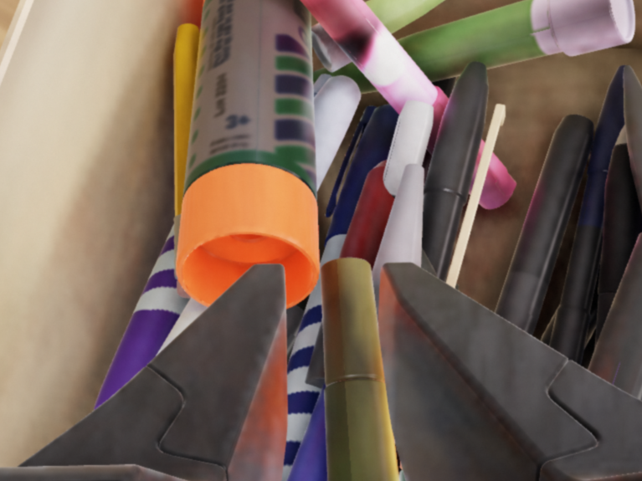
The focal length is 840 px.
In tool coordinates, the vertical delta from the gripper's pointing axis to the pens at 588,17 is 0.021 m up.
With respect to the fingers, the pens at 588,17 are located on the right.
Measured at the fingertips, my distance to the point at 54,209 is 0.069 m.
To be level with the pens at 588,17, the gripper must still advance 0.085 m.
Measured at the fingertips, my distance to the point at 304,217 is 0.040 m.
In the gripper's forward direction, the gap from the tips to the point at 482,178 measures 0.066 m.
